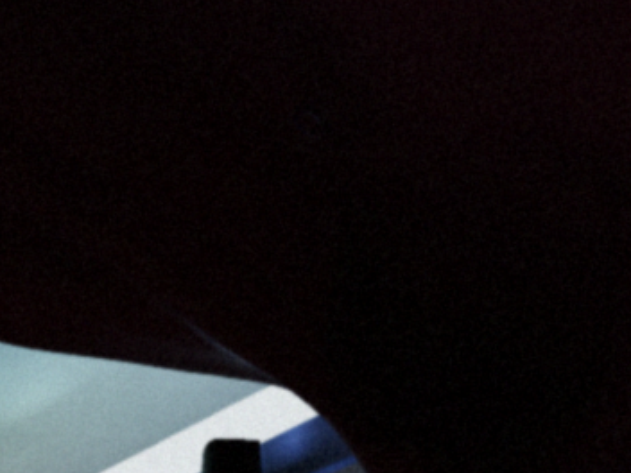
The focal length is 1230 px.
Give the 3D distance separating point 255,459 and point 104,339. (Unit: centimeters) 8.7 centimeters.
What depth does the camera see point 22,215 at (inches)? 8.4 inches.
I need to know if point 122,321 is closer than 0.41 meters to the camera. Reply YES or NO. YES.
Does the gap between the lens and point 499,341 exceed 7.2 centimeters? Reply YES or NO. YES.
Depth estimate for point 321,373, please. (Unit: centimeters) 19.9 centimeters.
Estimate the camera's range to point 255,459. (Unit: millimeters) 151 millimeters.
